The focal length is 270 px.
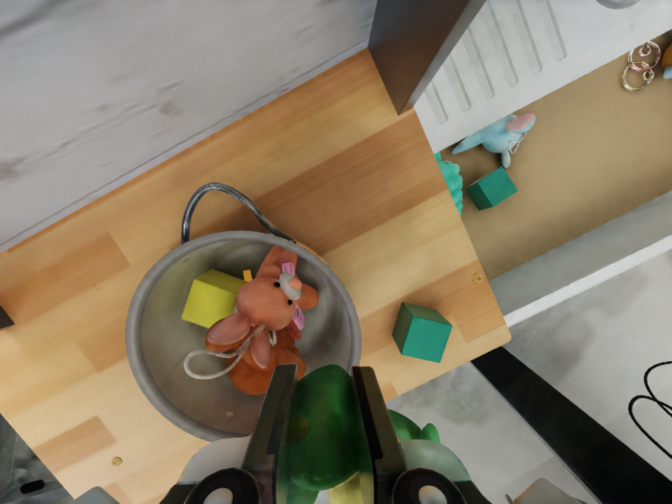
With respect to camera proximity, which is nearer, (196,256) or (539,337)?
(196,256)

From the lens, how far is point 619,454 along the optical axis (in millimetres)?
385

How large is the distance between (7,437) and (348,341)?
112.8cm

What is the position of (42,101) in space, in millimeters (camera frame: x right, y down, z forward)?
(-108, -56, 101)

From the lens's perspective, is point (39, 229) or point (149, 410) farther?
point (149, 410)

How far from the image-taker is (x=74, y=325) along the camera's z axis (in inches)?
8.35

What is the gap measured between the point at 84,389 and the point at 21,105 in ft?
0.733

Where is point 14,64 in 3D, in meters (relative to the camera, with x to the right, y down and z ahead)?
(-0.099, -0.058, 0.084)

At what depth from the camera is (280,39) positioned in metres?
0.135

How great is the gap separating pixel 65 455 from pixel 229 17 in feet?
1.131

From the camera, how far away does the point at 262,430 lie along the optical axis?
2.37 inches

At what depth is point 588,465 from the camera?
0.396m

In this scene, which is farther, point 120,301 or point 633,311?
point 633,311

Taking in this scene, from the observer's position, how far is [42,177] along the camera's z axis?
0.143 m

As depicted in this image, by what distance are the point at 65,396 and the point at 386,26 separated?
0.351 meters

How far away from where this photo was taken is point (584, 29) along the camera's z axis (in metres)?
0.188

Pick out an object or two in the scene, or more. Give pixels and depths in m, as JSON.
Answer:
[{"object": "light blue plush toy", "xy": [505, 141], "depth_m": 0.273}, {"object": "green cube block", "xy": [417, 325], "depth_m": 0.188}, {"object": "coral plush rabbit", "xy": [254, 300], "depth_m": 0.149}]

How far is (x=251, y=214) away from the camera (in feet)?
0.662
